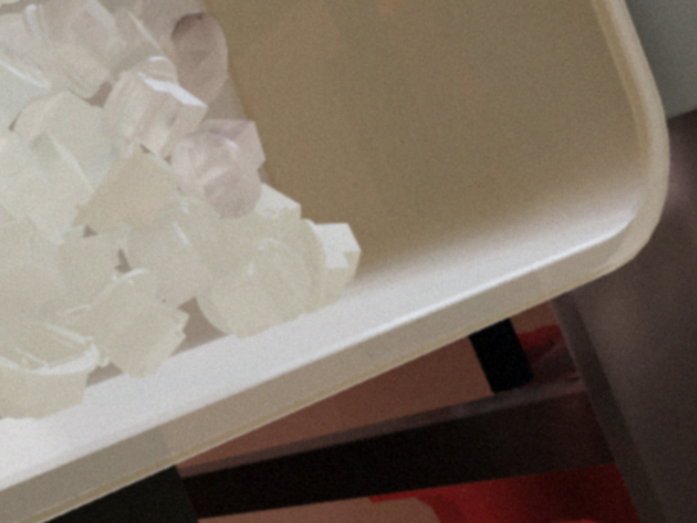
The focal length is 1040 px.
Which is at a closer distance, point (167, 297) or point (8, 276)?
point (8, 276)

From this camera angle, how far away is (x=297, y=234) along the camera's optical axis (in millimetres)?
321

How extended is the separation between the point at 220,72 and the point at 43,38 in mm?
74

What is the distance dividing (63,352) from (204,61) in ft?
0.402

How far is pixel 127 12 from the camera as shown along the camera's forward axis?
1.020 ft

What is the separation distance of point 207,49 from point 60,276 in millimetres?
114

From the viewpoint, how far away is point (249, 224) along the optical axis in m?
0.314

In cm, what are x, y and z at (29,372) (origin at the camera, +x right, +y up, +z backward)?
(-7.1, -2.5, -23.2)

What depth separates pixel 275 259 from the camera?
29.9 centimetres

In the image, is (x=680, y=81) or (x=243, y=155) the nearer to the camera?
(x=243, y=155)

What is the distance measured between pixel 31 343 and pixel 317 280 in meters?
0.089

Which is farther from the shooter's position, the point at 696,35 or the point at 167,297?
the point at 696,35

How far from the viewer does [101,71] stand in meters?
0.292

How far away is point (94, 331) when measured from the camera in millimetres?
262

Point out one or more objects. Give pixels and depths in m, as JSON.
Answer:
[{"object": "off-white plastic cap", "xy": [16, 376], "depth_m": 0.231}]

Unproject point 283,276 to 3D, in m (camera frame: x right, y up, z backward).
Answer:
(-0.019, -0.004, -0.300)

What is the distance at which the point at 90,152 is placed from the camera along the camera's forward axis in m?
0.307

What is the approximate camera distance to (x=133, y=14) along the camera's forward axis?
0.327 m
